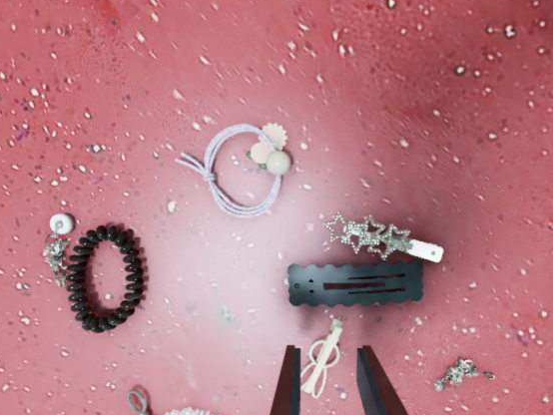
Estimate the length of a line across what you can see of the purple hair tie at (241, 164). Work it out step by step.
True span ~ 5.7 cm
Opposite edges: (212, 192), (282, 126)
Apparent span = sqrt((282 - 212)**2 + (192 - 126)**2) = 96 px
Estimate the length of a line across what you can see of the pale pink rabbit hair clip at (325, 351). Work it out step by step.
True span ~ 5.2 cm
Opposite edges: (305, 390), (341, 321)
Apparent span = sqrt((341 - 305)**2 + (390 - 321)**2) = 78 px
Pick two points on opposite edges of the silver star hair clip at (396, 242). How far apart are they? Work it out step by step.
True span ~ 7.2 cm
Opposite edges: (323, 224), (442, 253)
Apparent span = sqrt((442 - 323)**2 + (253 - 224)**2) = 122 px
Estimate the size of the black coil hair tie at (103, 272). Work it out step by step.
True span ~ 6.5 cm
Opposite edges: (99, 225), (109, 330)
Apparent span = sqrt((109 - 99)**2 + (330 - 225)**2) = 105 px
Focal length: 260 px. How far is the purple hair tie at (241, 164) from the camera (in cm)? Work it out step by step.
Distance = focal length * true span / apparent span = 260 * 5.7 / 96 = 15.4 cm
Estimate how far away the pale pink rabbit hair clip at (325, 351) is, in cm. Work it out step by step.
Distance = focal length * true span / apparent span = 260 * 5.2 / 78 = 17.3 cm
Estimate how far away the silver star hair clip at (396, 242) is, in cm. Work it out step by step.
Distance = focal length * true span / apparent span = 260 * 7.2 / 122 = 15.3 cm
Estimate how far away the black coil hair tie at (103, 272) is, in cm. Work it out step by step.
Distance = focal length * true span / apparent span = 260 * 6.5 / 105 = 16.1 cm
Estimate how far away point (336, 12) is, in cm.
15.2
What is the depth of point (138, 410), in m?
0.17
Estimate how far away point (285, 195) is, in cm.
16.3
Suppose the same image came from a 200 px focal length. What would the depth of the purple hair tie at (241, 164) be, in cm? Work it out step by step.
Distance = focal length * true span / apparent span = 200 * 5.7 / 96 = 11.9 cm
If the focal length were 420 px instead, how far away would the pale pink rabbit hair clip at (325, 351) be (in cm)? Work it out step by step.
Distance = focal length * true span / apparent span = 420 * 5.2 / 78 = 28.0 cm
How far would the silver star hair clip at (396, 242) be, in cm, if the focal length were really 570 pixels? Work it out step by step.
Distance = focal length * true span / apparent span = 570 * 7.2 / 122 = 33.6 cm
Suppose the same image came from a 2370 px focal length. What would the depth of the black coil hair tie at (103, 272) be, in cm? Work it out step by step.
Distance = focal length * true span / apparent span = 2370 * 6.5 / 105 = 146.7 cm
